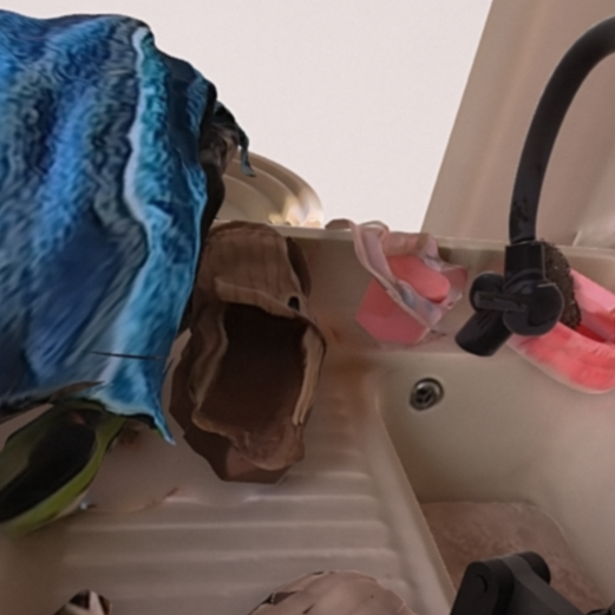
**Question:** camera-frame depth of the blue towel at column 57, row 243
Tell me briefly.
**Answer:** About 226 mm.

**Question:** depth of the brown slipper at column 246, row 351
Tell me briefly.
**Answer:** About 406 mm.

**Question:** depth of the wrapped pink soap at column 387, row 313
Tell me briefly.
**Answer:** About 547 mm.

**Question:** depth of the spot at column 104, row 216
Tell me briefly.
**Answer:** About 230 mm.

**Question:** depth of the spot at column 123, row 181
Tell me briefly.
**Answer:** About 228 mm.

